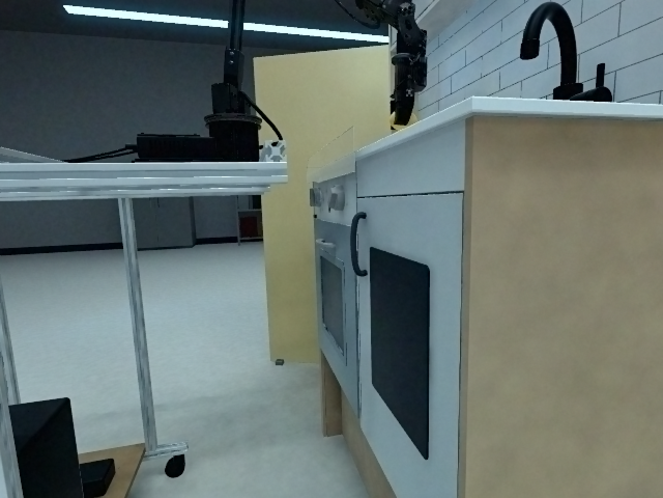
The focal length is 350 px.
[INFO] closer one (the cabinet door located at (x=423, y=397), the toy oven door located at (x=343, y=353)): the cabinet door
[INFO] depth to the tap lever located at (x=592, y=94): 0.403 meters
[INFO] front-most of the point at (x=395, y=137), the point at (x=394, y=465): the point at (x=395, y=137)
